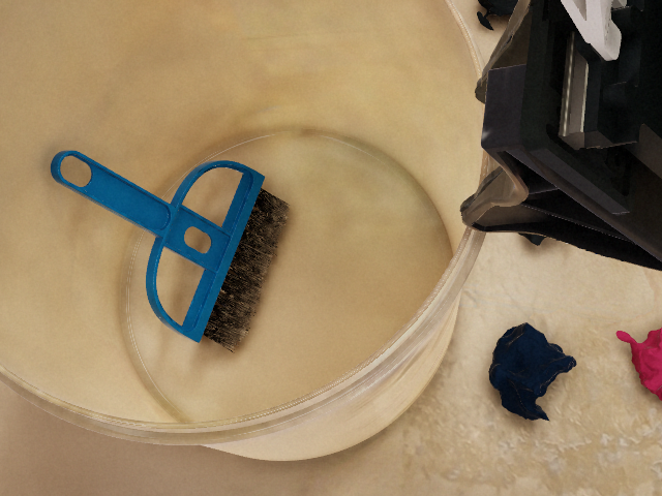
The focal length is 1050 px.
I want to know how far the dark blue scrap located at (542,361) is from the camera. Use cm. Just the number. 58.9
What is the distance between the camera and point (10,216)? Use cm. Just the number. 50.7
Now find how far the blue hand brush located at (138,200) is from the dark blue scrap located at (542,361). Use cm. Just the number. 24.0
Guess how far point (636,477) is from the lens. Use cm. Just the number. 59.1
Tell me the distance from the camera to the blue hand brush located at (138,200). Use cm. Just the number. 56.9
